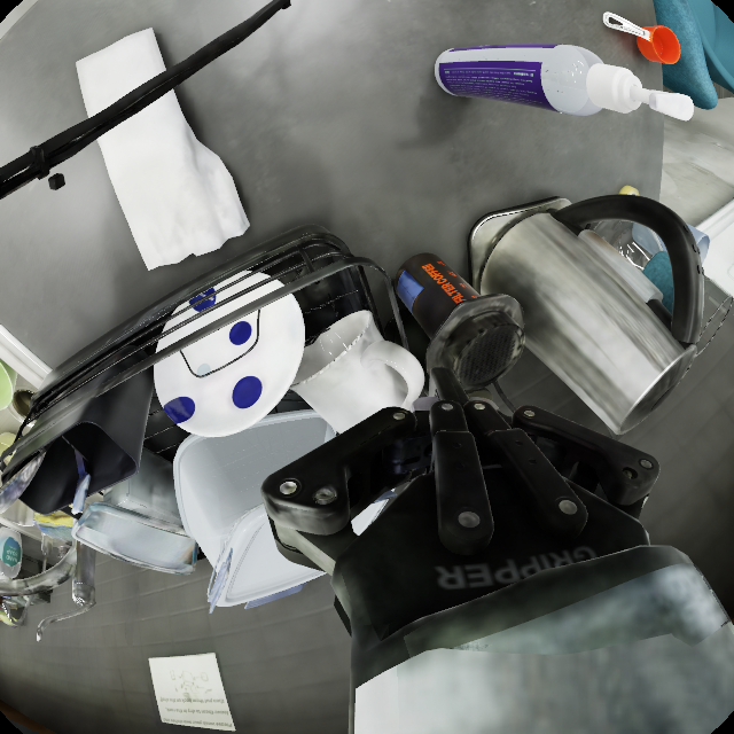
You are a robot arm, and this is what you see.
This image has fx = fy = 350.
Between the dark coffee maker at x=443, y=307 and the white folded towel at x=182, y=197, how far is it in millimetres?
236 millimeters
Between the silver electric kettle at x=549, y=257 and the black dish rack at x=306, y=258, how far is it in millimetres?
232 millimeters
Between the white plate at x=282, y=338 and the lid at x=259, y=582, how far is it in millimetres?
233 millimeters
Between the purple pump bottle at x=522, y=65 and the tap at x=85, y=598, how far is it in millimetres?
787 millimeters
